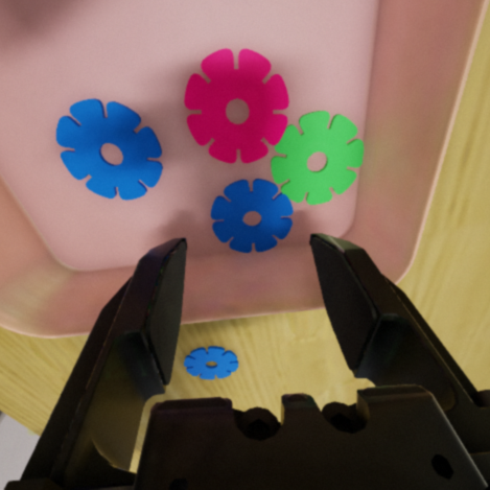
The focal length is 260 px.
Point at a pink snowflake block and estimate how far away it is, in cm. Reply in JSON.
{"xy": [249, 91], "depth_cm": 10.0}
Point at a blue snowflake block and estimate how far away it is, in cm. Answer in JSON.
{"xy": [93, 112], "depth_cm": 10.1}
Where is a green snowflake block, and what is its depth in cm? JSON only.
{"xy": [299, 148], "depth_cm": 11.3}
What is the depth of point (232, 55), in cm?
9.4
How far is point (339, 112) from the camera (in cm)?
10.8
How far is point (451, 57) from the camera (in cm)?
7.0
